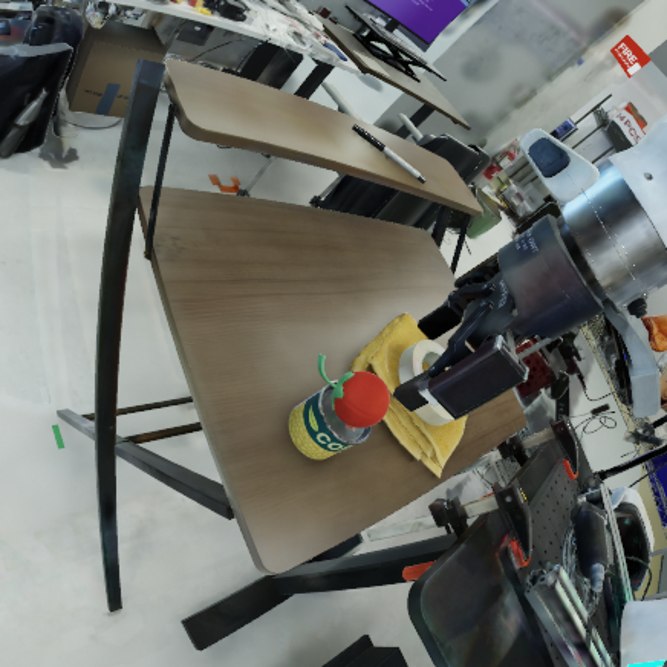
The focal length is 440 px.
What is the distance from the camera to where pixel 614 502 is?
24.56 inches

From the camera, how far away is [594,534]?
50.8 centimetres

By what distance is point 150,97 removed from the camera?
40.9 cm

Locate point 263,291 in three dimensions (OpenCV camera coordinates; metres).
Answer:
(-0.081, -0.049, 0.510)

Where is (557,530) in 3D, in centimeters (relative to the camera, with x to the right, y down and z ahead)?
(32.4, 27.2, 53.1)

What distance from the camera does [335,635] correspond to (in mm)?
1041

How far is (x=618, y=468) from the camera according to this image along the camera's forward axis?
714 mm

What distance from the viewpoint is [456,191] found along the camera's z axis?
0.770 m

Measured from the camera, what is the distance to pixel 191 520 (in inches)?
38.70

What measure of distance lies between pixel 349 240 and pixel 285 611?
0.938 metres

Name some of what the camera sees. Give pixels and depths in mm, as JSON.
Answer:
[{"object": "red tomato", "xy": [355, 404], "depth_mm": 376}, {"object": "black cylindrical handle", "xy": [600, 551], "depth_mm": 477}]

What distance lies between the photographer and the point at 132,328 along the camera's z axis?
115.0 cm

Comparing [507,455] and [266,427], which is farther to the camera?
[507,455]

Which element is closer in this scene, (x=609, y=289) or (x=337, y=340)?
(x=609, y=289)

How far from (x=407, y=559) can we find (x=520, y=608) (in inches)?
10.90

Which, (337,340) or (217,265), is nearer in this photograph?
(217,265)

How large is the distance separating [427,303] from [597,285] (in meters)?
0.509

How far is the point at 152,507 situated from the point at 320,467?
0.711 metres
